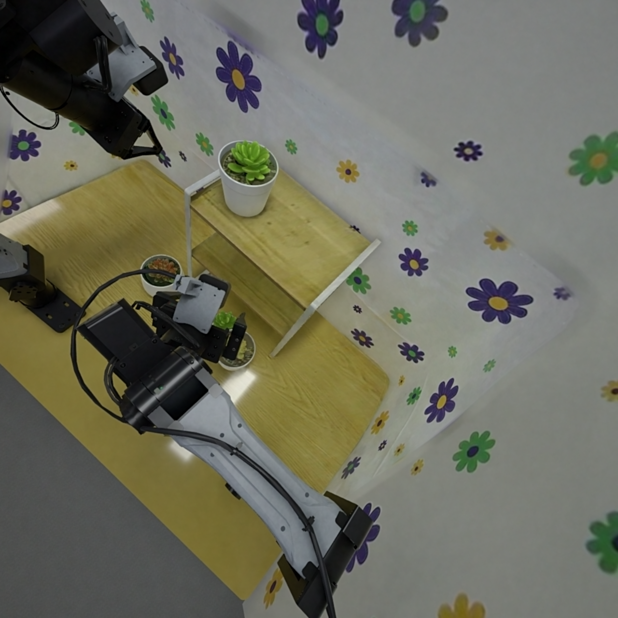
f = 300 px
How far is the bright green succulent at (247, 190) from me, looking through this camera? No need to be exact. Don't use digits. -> forty-five centimetres
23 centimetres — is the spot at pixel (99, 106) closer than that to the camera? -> no
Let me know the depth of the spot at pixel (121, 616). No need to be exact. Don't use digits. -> one hundred four centimetres
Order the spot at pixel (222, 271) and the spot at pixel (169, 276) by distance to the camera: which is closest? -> the spot at pixel (169, 276)
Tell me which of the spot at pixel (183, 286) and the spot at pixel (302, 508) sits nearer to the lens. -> the spot at pixel (302, 508)
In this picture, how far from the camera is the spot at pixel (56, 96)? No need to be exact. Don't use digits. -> thirty-two centimetres
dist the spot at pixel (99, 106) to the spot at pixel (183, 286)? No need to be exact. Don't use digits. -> twenty-four centimetres
